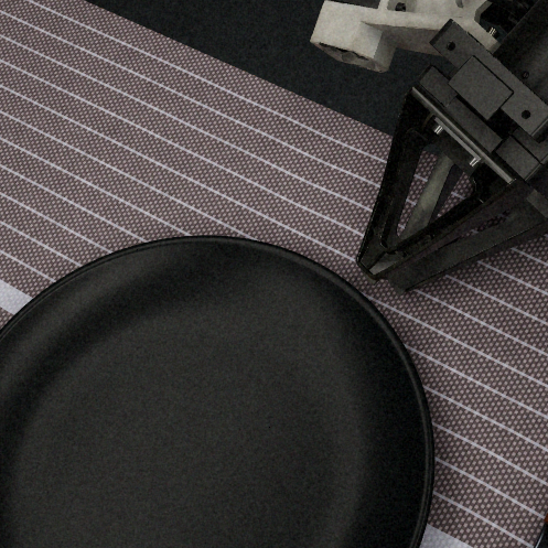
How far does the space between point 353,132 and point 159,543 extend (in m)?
0.214

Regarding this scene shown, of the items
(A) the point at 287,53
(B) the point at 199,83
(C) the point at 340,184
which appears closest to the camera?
(C) the point at 340,184

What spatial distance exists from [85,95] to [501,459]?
0.279m

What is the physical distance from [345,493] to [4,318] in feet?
0.606

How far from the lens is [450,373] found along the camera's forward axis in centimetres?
57.0

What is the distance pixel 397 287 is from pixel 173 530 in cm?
14.2

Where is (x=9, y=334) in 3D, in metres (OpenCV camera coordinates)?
(-0.118, 0.027, 0.594)

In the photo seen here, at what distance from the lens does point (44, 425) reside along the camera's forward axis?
0.583m

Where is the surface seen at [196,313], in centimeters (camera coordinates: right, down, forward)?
(-3.4, 1.8, 59.5)

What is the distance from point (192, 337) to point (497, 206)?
15.1 cm

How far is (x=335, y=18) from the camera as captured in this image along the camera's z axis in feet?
1.919

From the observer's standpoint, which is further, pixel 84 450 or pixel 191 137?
pixel 191 137

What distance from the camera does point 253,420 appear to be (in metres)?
0.567

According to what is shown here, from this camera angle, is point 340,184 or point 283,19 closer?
point 340,184

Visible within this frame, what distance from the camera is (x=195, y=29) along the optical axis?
1.508 m

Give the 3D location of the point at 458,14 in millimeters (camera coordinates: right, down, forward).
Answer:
(79, -111, 570)

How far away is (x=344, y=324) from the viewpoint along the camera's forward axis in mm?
574

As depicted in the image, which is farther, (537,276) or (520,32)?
(537,276)

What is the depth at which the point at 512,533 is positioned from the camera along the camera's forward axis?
535 millimetres

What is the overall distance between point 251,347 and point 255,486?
63 mm

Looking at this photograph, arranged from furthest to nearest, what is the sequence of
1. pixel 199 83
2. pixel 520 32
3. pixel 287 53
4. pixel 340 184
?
pixel 287 53
pixel 199 83
pixel 340 184
pixel 520 32

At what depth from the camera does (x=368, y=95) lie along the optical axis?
1427 mm

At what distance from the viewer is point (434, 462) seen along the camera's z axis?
0.534 m
